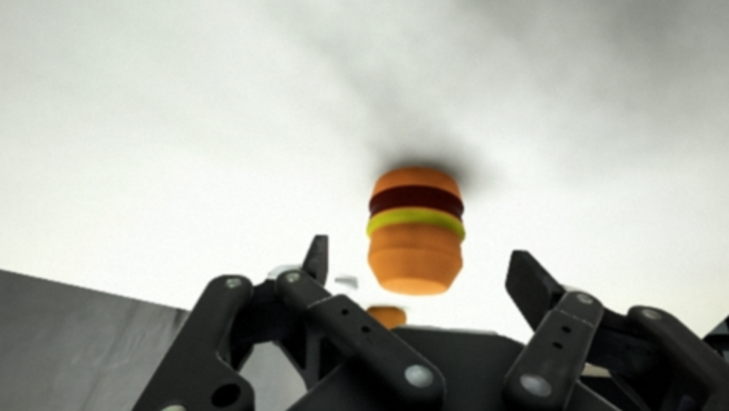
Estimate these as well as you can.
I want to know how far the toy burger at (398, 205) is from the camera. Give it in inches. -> 6.6 inches
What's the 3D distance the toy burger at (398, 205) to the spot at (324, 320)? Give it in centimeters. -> 8.8 centimeters
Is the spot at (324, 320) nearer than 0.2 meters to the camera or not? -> Yes
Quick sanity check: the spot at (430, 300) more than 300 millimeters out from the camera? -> Yes
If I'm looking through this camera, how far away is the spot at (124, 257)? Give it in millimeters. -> 417 millimeters
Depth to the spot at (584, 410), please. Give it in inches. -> 3.0 inches
